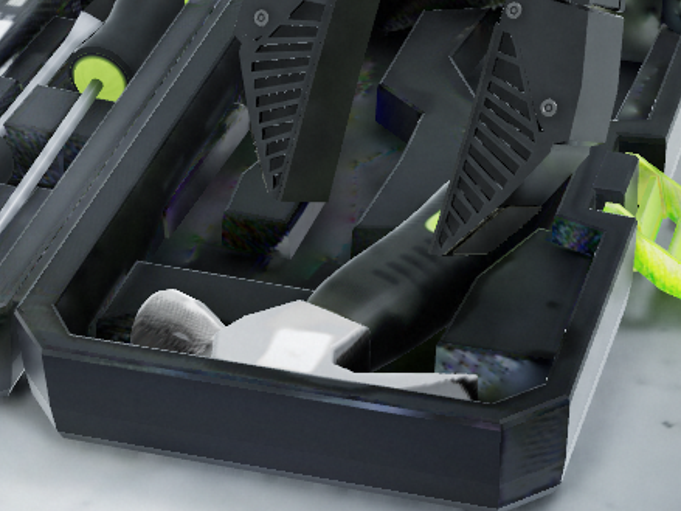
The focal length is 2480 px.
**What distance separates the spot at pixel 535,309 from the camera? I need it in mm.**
683 millimetres.

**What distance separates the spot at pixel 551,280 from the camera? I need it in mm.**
695 millimetres.

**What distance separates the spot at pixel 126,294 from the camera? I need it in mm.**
706 millimetres.

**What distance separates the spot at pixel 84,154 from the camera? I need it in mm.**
737 millimetres.

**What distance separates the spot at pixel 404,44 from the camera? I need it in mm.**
818 millimetres.

